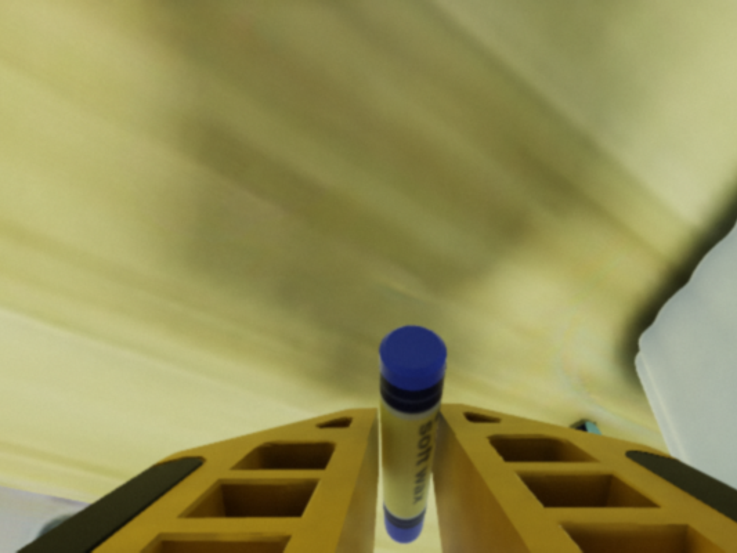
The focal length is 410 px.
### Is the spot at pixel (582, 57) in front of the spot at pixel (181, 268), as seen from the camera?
Yes

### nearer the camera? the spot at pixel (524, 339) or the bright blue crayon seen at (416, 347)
The bright blue crayon seen at (416, 347)

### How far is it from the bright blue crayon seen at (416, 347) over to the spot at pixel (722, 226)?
About 10.6 centimetres

